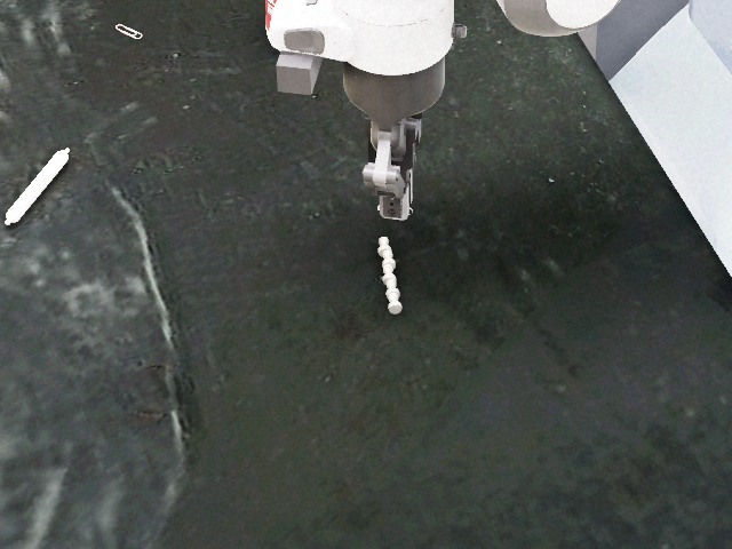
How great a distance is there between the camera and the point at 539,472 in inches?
72.09

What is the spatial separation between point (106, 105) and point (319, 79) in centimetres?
18.1

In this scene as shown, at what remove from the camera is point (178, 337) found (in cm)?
193.5

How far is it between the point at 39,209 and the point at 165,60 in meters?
0.207

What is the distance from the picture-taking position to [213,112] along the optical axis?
2.120 metres

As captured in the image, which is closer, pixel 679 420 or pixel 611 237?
pixel 679 420

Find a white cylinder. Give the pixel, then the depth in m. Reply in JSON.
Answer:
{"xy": [56, 159], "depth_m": 2.065}

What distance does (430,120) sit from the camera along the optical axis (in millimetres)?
2108

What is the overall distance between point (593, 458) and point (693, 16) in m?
0.697

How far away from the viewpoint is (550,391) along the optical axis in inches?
74.31

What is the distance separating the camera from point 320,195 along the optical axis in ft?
6.711

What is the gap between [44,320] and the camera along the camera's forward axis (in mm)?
1951

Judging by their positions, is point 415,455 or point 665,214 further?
point 665,214

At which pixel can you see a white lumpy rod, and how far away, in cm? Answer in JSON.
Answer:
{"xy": [387, 267], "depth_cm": 197.4}

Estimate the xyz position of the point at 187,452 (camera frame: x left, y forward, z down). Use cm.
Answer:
(13.1, 185.2, 13.0)

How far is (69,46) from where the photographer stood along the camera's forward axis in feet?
7.172

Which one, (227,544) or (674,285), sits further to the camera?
(674,285)

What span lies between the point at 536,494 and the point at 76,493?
1.091 feet

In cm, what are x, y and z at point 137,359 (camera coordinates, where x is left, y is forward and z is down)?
(17.3, 191.9, 6.5)
